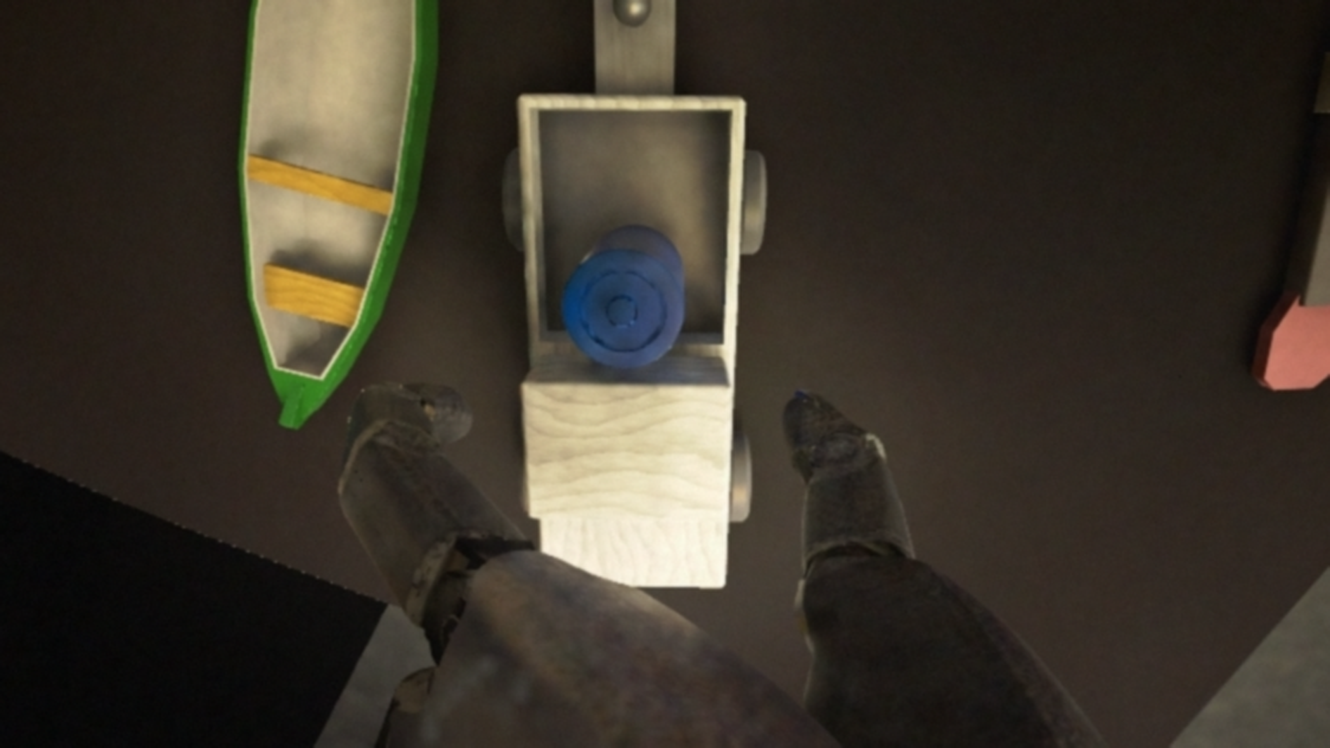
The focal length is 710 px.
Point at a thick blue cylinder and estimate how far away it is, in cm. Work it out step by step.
Position in the image: (608, 302)
Edge pixels: (563, 296), (684, 296)
Span in the image = 684 - 563 = 121 px
True span ≈ 3.3 cm
Depth = focal length · true span / span in the image = 710 · 3.3 / 121 = 19.4 cm
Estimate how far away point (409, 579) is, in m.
0.112
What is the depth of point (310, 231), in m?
0.276
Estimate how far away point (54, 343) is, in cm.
29.6
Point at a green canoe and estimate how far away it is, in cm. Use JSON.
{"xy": [302, 245], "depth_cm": 27.7}
